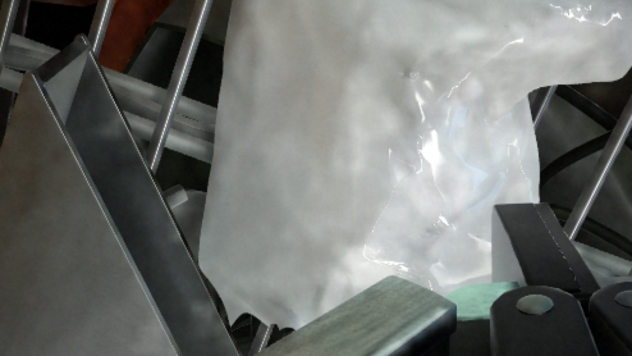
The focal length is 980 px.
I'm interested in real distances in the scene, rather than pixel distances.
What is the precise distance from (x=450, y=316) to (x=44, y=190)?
0.11 m

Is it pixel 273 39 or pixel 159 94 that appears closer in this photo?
pixel 273 39

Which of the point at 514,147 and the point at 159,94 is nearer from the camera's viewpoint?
the point at 514,147

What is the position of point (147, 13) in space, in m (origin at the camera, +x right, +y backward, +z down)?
(-0.061, -0.358, -0.059)

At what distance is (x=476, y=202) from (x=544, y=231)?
5.3cm

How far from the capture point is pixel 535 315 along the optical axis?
4.79 inches

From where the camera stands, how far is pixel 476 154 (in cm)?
20.0

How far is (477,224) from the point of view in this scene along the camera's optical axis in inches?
8.15

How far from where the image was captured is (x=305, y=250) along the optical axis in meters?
0.21

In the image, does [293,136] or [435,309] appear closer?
[435,309]

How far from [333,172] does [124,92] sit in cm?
7.1

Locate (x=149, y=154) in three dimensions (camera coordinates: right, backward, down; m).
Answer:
(-0.039, -0.233, -0.006)

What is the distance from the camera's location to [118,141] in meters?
0.23

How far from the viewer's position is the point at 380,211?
7.79 inches

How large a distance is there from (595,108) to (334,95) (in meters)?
0.15

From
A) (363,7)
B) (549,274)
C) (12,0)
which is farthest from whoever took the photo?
(12,0)

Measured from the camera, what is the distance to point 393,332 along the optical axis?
0.368 ft

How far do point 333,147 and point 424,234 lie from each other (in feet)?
0.09

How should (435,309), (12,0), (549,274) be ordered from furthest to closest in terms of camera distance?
1. (12,0)
2. (549,274)
3. (435,309)

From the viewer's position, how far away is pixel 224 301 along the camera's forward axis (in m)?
0.23

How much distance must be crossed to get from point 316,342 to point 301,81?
0.330 ft

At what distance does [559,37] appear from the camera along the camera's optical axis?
185 millimetres

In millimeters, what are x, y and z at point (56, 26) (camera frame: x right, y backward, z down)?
(-102, -393, -60)
